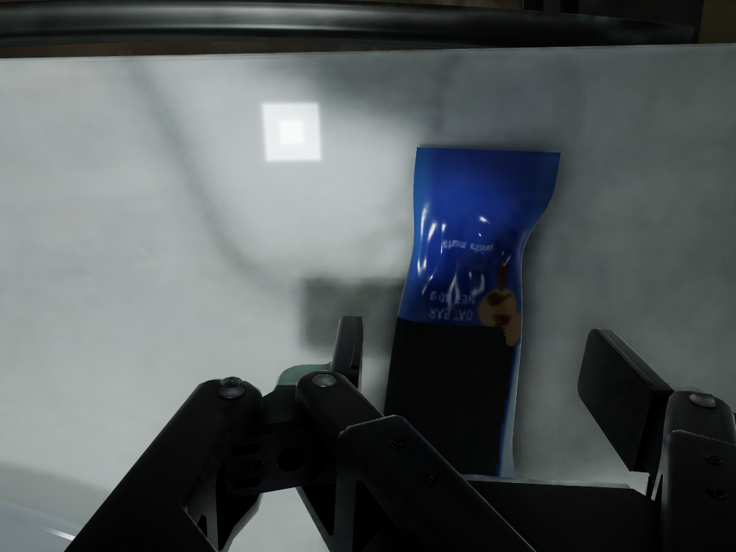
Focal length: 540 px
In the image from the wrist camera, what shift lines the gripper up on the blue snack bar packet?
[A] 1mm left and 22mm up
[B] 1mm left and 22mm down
A

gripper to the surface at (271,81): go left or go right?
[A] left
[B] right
A

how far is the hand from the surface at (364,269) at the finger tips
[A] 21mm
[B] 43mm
B

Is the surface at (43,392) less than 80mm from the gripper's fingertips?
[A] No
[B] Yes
A

